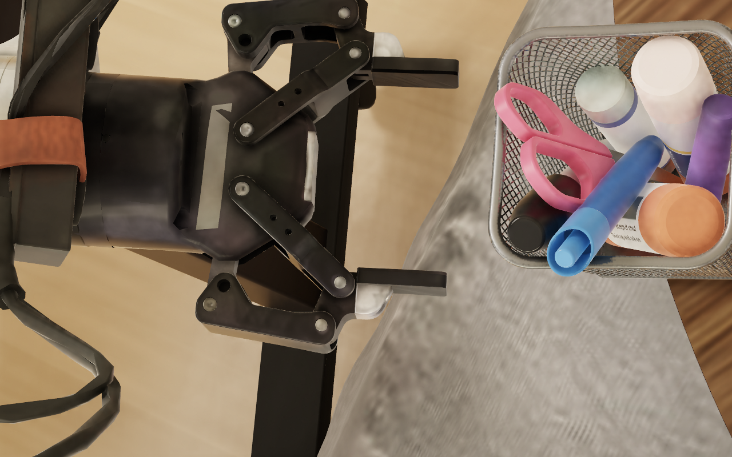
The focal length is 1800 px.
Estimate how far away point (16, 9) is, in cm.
129.0
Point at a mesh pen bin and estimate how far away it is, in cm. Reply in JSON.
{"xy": [559, 32], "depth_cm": 72.0}
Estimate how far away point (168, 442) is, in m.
1.935
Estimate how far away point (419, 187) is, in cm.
188.5
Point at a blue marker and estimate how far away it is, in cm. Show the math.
Position in the image: (571, 239)
Opposite edges: (590, 192), (622, 216)
Span in the image = sqrt((622 - 590)^2 + (216 - 192)^2) = 40 px
Physical span ≈ 1.6 cm
Depth = focal length * physical span / span in the image = 1800 * 1.6 / 40 = 72.0 cm
